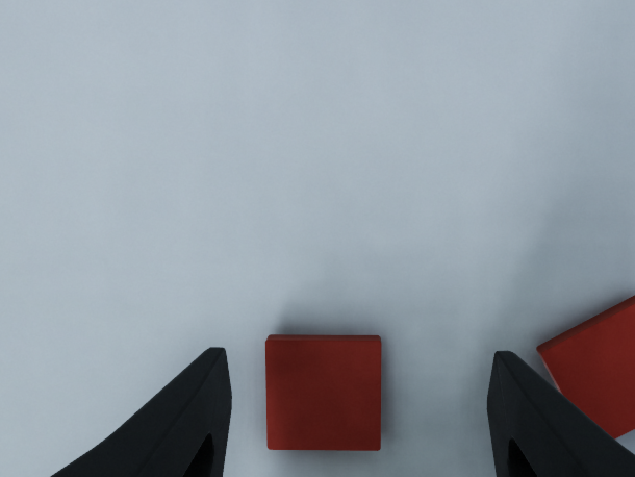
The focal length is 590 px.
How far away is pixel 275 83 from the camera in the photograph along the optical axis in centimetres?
12.7

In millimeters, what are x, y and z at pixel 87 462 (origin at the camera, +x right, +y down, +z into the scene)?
(-26, 26, 69)

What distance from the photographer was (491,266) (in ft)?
0.426

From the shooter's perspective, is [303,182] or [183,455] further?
[303,182]

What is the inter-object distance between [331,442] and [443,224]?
55 millimetres

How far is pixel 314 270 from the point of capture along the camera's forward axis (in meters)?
0.132

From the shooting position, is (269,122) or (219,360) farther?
(269,122)

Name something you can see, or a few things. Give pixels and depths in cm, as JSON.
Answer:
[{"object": "red square tile", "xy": [322, 393], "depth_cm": 13.2}]

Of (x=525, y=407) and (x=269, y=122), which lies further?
(x=269, y=122)

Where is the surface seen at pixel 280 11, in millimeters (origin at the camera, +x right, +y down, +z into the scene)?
(-8, -48, 124)

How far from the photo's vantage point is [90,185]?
0.132 metres

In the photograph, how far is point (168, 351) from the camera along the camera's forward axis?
5.39 inches

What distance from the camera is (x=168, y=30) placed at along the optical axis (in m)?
0.126

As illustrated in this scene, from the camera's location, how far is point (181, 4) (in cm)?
12.5

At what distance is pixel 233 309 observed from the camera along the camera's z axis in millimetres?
135

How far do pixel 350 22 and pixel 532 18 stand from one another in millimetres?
39

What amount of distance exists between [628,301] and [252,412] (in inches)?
3.48
